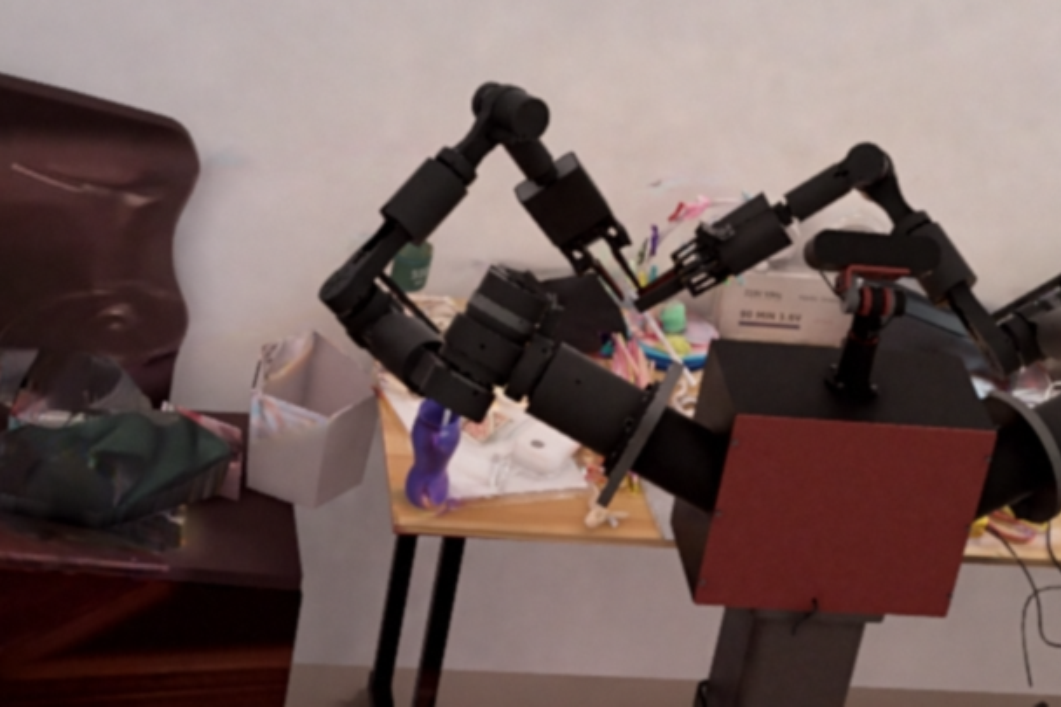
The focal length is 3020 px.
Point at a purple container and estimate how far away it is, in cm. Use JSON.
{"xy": [440, 439], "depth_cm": 407.2}
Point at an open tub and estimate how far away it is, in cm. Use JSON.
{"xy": [309, 407], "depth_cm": 459.6}
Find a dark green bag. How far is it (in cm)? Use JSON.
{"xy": [102, 446], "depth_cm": 431.6}
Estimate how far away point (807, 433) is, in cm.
345.1
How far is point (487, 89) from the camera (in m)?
3.924
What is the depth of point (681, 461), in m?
3.488
